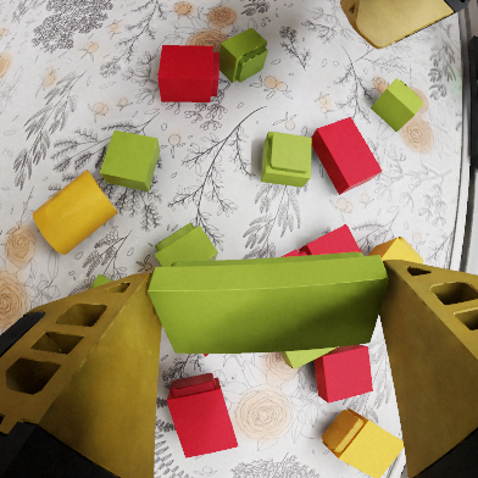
Q: Tell me the sideways distance I'd have to cover to line up with the yellow-orange toy block at [64, 226].
A: left 12.1 cm
Q: fingertips to the red toy brick at [334, 372], forward component along the tool axis only?
A: 3.1 cm
Q: Left/right offset of the red toy brick at [334, 372] with respect to the end effector?
A: right 4.2 cm
Q: Estimate how much forward motion is left before the fingertips draw level with the yellow-orange toy block at [64, 226].
A: 7.9 cm
